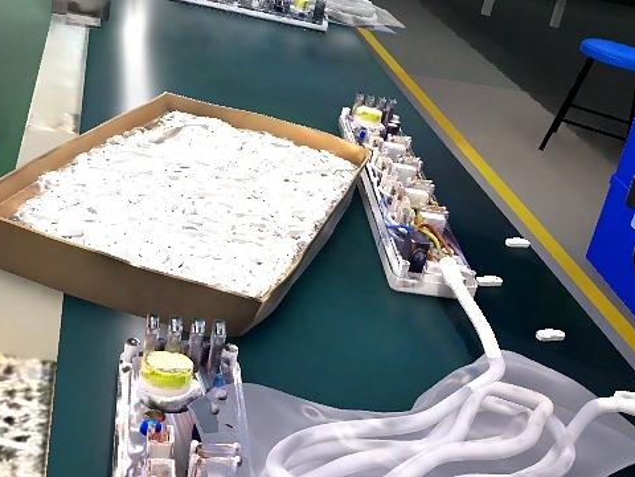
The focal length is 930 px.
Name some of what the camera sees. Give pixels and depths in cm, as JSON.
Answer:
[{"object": "white cord", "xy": [458, 289], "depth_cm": 60.4}, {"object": "long narrow electronic strip", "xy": [396, 221], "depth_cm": 69.2}, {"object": "shallow open-top box", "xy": [52, 261], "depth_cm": 54.2}]

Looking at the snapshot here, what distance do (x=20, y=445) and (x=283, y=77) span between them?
69.0cm

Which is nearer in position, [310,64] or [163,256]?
[163,256]

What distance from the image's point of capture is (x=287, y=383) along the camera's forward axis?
1.671ft

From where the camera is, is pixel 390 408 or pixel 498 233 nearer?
pixel 390 408

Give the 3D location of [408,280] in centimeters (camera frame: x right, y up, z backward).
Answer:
(6.1, -2.8, -62.9)

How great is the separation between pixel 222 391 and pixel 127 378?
62 millimetres

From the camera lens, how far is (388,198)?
28.77 inches

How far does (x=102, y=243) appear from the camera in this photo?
1.844 feet

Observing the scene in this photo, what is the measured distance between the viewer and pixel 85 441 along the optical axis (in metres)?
0.435

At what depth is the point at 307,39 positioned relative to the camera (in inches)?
48.81

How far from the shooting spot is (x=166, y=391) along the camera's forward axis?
1.448ft

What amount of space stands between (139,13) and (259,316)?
743 mm

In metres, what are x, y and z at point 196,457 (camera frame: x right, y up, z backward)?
(-0.050, -0.091, -0.391)

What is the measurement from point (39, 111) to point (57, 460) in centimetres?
45.1

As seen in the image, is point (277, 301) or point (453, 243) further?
point (453, 243)

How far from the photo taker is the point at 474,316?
0.579 metres

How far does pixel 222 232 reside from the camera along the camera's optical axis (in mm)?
603
